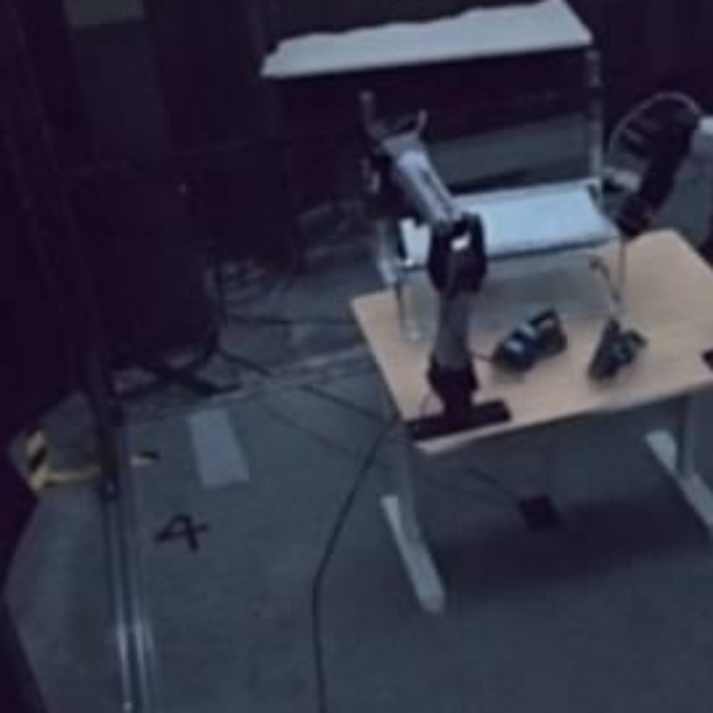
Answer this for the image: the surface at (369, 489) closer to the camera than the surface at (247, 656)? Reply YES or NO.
NO
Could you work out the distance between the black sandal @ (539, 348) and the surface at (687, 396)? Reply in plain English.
Around 0.60 m, point to point.
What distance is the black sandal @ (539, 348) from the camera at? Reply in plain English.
Looks like 2.57 m.
